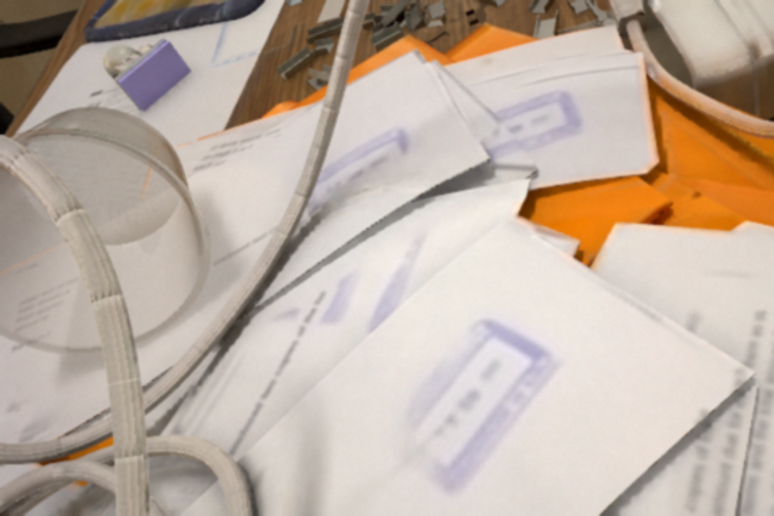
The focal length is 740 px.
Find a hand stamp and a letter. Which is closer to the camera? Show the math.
Hand stamp: pixel (155, 78), depth ≈ 51.3 cm
Letter: pixel (564, 131), depth ≈ 25.6 cm
Comparison: 25.6 < 51.3
Closer: letter
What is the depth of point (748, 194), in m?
0.233
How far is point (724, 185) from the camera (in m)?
0.240
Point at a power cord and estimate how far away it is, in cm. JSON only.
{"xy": [20, 164], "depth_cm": 14.1}
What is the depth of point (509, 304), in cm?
20.2
